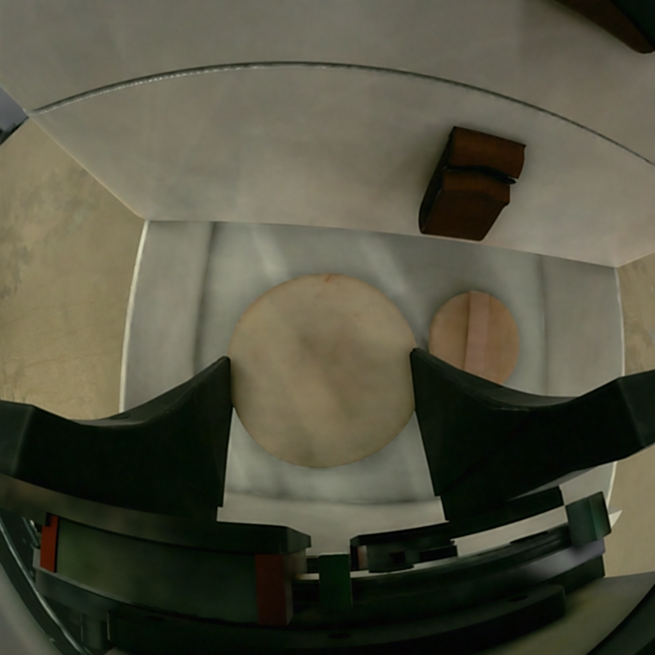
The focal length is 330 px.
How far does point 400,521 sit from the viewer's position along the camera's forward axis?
0.15m

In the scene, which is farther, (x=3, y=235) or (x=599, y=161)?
(x=3, y=235)

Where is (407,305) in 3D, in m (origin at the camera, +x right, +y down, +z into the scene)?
(0.047, -0.013, 0.191)

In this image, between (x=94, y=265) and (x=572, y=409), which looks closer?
(x=572, y=409)

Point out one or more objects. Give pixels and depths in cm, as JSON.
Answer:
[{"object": "round cream disc", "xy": [350, 385], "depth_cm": 14.0}]

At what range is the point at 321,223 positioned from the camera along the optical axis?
0.12m

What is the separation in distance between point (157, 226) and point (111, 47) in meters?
0.10

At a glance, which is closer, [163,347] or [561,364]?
[163,347]

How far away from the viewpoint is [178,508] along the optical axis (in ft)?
0.26

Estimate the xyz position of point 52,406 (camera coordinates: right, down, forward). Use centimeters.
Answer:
(-21.2, 6.1, 18.5)

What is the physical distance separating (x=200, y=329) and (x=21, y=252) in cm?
21.8

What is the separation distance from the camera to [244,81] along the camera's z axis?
52mm

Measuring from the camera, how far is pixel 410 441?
0.18 m

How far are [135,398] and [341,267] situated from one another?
13.3 centimetres

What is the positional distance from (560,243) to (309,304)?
0.377 feet

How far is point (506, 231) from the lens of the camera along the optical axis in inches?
4.28

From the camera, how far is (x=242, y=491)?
174 millimetres

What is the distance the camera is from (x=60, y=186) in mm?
210
